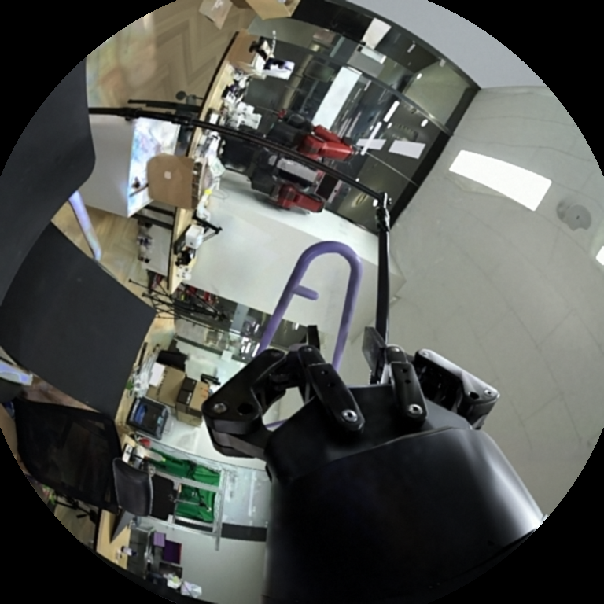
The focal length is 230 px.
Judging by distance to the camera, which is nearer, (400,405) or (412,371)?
(400,405)

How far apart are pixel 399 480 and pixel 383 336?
12.10 inches

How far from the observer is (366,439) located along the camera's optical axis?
0.065 m

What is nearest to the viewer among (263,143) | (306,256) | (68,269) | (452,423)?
(452,423)

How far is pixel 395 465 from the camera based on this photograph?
0.032 metres

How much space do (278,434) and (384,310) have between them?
30.4 cm

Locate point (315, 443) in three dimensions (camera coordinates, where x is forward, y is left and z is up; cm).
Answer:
(6.4, -0.5, -4.7)

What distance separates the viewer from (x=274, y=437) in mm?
68

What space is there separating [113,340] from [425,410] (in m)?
0.860

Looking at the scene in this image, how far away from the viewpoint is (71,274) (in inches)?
18.32

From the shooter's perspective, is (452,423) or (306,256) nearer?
(452,423)

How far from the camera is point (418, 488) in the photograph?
0.084 ft

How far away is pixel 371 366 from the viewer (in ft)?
0.475

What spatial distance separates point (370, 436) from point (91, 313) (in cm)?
85.7

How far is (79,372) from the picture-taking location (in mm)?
438

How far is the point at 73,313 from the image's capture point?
0.461 m

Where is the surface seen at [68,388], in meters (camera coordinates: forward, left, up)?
(0.387, 0.727, -0.270)
